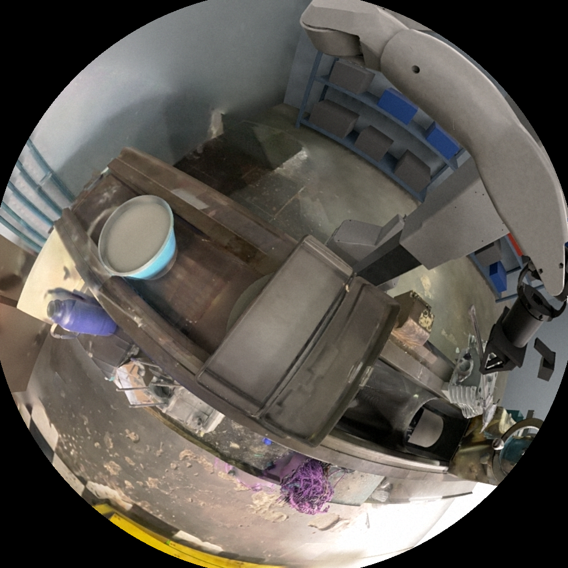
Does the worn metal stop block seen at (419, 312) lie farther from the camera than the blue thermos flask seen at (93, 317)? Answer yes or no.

no

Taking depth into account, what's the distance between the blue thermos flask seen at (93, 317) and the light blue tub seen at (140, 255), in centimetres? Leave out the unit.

41.9

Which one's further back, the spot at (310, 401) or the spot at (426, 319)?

spot at (426, 319)

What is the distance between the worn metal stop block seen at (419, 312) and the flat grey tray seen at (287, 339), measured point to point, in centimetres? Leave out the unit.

27.8

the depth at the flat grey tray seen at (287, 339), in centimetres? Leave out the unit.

30.9

